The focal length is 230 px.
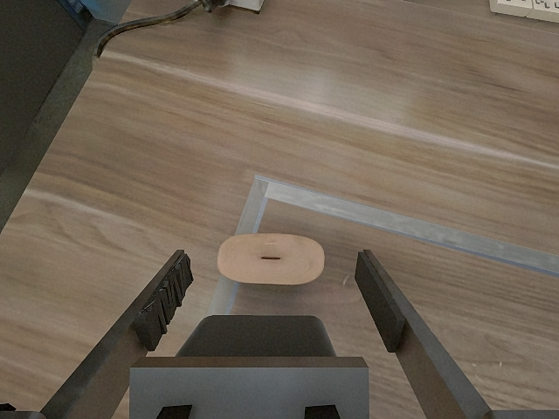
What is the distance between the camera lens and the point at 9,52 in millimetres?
1056

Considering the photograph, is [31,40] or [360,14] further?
[31,40]

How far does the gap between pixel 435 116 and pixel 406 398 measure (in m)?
0.265

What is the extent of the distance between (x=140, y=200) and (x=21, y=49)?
5.182 feet

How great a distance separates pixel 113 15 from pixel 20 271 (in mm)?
1714

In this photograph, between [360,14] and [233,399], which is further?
[360,14]

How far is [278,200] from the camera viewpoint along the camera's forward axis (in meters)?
0.224

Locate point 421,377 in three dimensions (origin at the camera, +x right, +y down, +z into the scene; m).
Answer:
(0.048, 0.057, 0.078)

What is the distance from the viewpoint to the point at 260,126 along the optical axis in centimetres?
24.1

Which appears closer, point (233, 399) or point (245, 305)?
point (233, 399)

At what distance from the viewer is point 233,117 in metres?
0.243

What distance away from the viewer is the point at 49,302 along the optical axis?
0.204m

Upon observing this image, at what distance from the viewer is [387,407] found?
7.37 inches

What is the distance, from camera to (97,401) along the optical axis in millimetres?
69

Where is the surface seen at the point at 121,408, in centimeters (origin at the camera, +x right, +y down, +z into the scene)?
(-12.7, 16.1, 18.7)

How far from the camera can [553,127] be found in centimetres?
24.1

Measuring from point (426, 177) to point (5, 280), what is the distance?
1.324 ft
